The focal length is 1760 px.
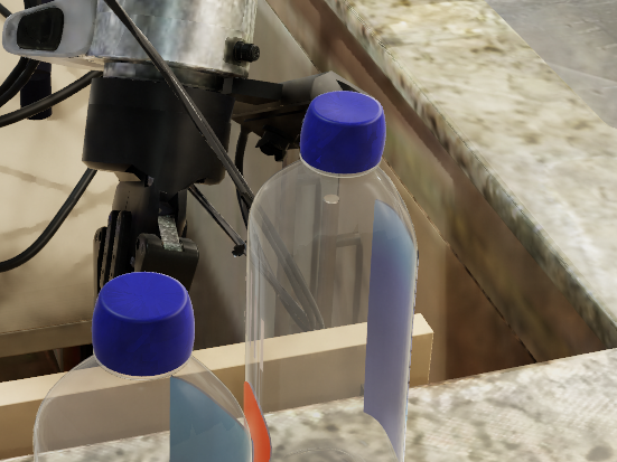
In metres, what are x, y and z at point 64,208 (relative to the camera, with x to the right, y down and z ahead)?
(-0.139, -0.013, 1.005)

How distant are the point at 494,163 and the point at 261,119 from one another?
133mm

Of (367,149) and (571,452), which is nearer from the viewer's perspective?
(367,149)

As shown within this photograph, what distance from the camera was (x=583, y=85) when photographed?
1.405 meters

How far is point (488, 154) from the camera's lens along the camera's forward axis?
98.9 cm

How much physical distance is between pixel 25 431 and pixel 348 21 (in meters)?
0.413

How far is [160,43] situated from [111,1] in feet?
0.349

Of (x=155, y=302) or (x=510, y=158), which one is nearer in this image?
(x=155, y=302)

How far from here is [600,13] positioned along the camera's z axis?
151.6 centimetres

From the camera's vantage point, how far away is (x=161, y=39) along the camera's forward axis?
0.877 m

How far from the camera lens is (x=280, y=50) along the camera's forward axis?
138.3 cm

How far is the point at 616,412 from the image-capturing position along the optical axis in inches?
31.25

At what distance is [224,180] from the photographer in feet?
5.232

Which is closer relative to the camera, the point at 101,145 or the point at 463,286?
the point at 101,145

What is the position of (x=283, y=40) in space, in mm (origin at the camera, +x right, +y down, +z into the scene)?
(-19, -149, 1371)

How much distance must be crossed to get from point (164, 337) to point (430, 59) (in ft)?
1.928

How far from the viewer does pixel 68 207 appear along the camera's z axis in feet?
3.301

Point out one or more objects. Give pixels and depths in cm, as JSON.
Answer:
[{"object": "bottle", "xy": [321, 246], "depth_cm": 64.7}]
